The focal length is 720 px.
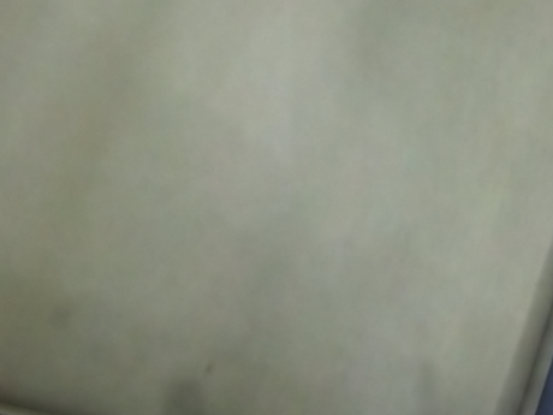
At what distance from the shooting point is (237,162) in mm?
180

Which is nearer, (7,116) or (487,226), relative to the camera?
(7,116)

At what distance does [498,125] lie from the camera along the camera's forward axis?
264 mm

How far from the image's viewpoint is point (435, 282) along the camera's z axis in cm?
24.8

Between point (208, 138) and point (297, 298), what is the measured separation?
0.054 metres

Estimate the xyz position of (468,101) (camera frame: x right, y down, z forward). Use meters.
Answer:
(0.066, -0.037, 0.248)

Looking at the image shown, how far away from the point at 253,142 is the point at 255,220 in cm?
2.0

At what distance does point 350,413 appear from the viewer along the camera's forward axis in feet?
0.736

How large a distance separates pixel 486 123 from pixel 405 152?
4.9cm

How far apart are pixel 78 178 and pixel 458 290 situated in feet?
0.509

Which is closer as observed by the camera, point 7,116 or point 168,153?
point 7,116

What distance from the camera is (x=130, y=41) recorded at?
15.7cm

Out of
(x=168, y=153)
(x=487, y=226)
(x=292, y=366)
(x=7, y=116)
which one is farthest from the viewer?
(x=487, y=226)

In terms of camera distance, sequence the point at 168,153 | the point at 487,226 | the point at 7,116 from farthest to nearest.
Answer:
the point at 487,226 > the point at 168,153 > the point at 7,116

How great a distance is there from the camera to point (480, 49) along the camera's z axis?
24.9 cm

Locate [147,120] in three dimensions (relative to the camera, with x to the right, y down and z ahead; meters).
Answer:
(-0.028, -0.019, 0.162)

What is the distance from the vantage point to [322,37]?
19.5 cm

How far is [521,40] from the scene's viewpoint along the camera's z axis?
0.268 metres

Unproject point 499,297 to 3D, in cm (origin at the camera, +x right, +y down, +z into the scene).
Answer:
(8.9, 3.6, 28.1)

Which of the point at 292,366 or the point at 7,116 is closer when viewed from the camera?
the point at 7,116

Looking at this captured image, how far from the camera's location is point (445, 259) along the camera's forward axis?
25.0cm

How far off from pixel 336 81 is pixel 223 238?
56mm

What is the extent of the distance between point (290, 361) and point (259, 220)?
0.143ft
